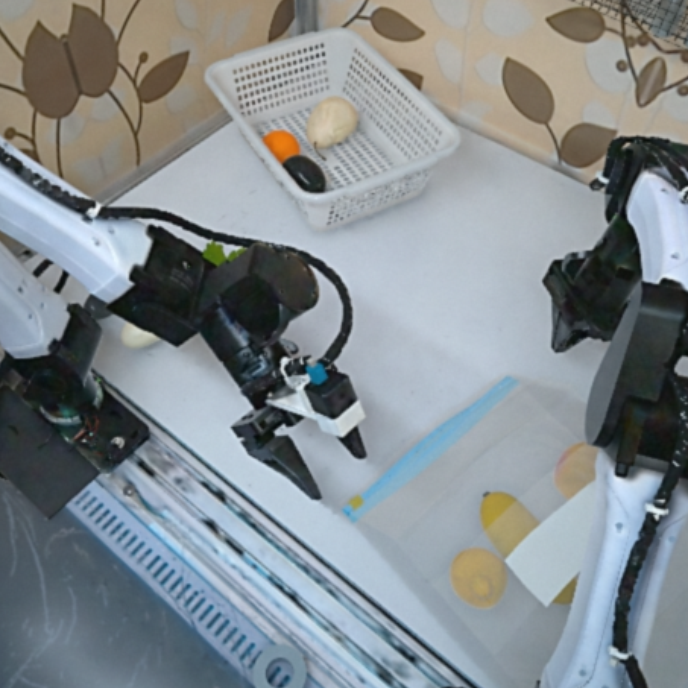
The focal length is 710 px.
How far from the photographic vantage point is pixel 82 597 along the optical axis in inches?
27.88

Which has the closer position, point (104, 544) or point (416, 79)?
point (104, 544)

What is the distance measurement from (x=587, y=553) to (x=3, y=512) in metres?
0.58

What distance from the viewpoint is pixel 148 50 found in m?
1.03

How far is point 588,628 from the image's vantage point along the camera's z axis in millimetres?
511

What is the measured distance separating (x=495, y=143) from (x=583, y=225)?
0.686ft

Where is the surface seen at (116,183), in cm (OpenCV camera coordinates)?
(-36.6, -25.9, 112.7)

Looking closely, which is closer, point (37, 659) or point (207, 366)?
point (37, 659)

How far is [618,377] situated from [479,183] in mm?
656

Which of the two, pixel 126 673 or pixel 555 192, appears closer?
pixel 126 673

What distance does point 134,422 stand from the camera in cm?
80.8

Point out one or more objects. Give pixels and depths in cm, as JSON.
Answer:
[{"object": "tape roll", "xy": [287, 655], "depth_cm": 66.7}, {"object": "cream pear-shaped produce", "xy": [327, 126], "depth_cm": 106.7}, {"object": "white plastic basket", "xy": [219, 72], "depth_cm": 106.4}]

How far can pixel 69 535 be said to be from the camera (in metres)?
0.74

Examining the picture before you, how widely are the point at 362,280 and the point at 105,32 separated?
0.49 meters

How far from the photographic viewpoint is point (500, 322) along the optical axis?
3.035ft

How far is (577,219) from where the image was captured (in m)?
1.04

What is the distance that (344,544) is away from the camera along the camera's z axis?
75.0 centimetres

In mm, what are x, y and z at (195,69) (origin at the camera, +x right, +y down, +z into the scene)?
(-240, -444, 1127)
